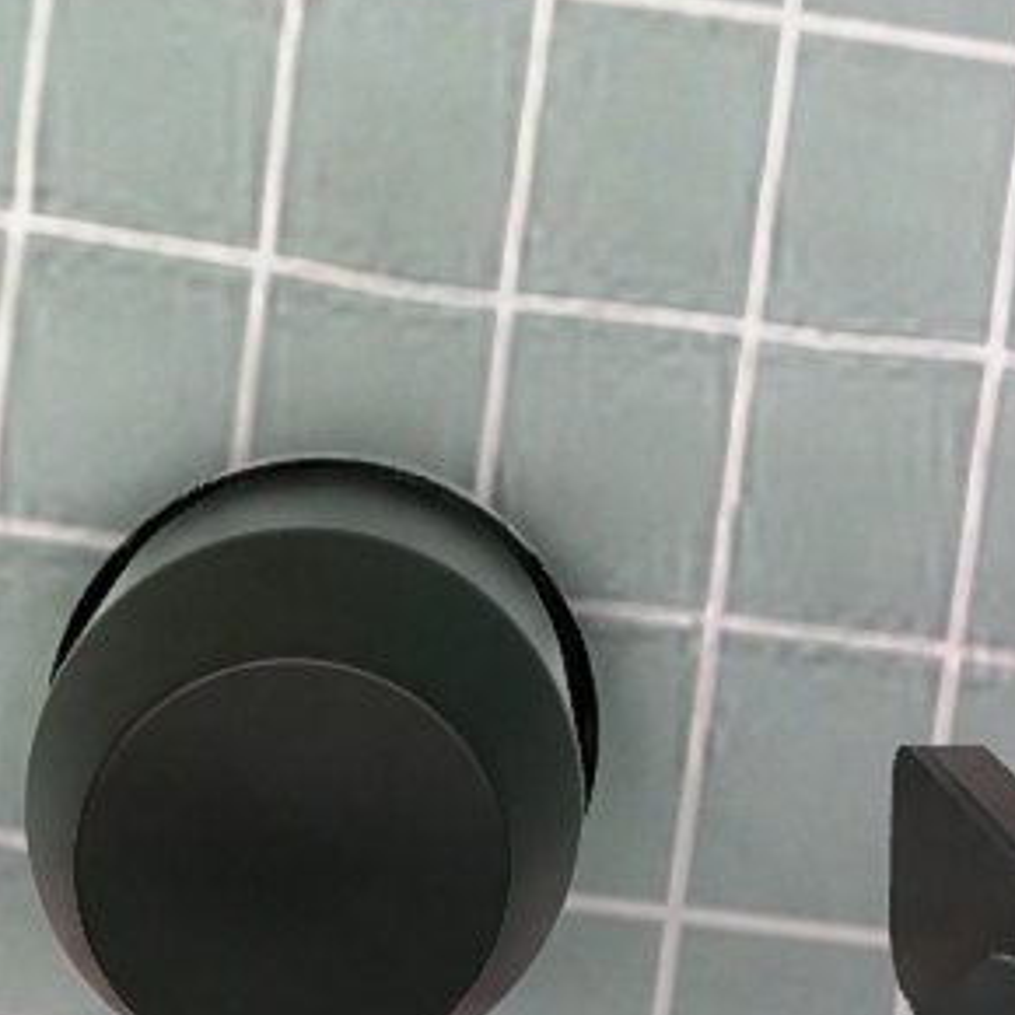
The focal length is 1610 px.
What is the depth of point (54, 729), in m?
0.198
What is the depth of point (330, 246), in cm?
25.3
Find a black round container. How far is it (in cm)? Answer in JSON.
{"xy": [327, 743], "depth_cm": 18.4}
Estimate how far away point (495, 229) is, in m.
0.254
